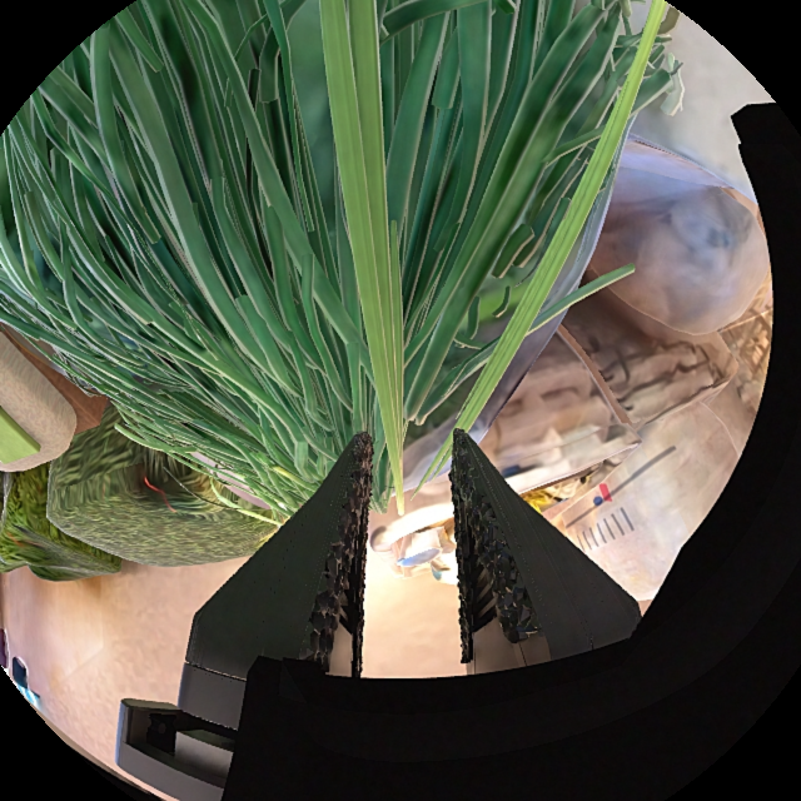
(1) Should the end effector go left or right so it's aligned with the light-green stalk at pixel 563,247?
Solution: right
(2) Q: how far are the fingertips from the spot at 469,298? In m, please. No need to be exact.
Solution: 0.06m
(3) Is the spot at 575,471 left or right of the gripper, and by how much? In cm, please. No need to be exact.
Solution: 25cm to the right
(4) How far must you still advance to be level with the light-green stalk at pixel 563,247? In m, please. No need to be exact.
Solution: 0.03m
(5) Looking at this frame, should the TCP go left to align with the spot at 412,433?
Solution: no
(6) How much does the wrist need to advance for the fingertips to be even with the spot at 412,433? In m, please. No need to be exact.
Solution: 0.19m
